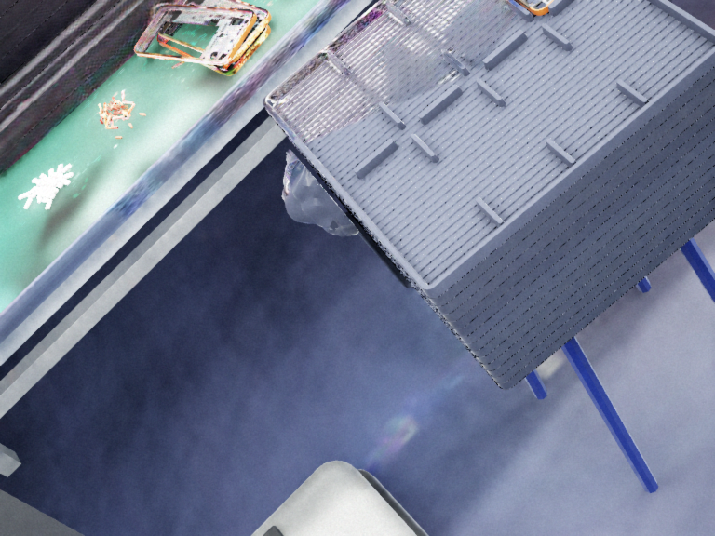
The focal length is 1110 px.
From the ribbed tray @ <521, 332> to the spot at pixel <217, 452> it is 1.00m.
Looking through the camera, the ribbed tray @ <521, 332> is about 1.14m away.
Between the spot at pixel <139, 441> and the spot at pixel <411, 509>, the one more in the foreground is the spot at pixel <411, 509>.
